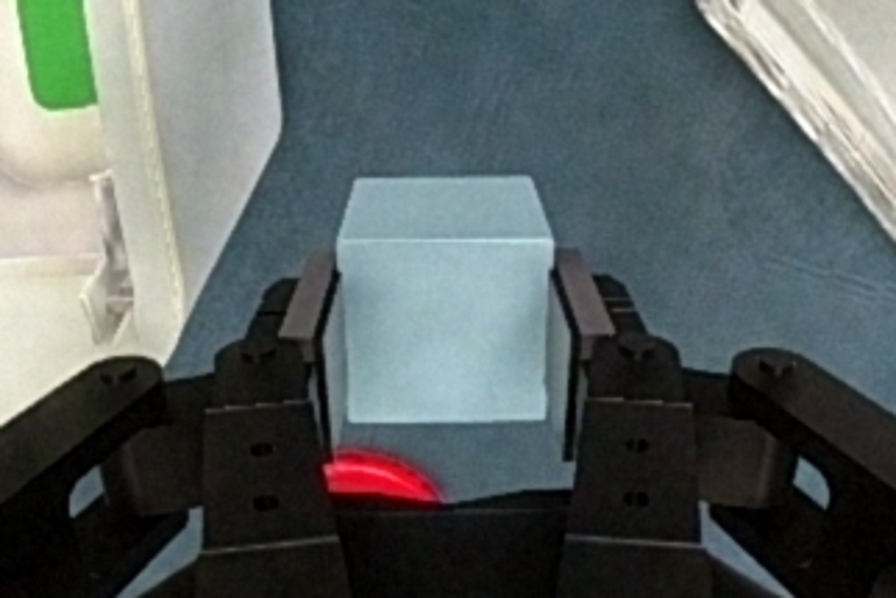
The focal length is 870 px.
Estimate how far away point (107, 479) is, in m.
0.108
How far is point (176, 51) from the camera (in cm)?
19.4
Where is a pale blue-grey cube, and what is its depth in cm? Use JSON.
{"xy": [435, 321], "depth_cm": 14.7}
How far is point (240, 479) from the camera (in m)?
0.080
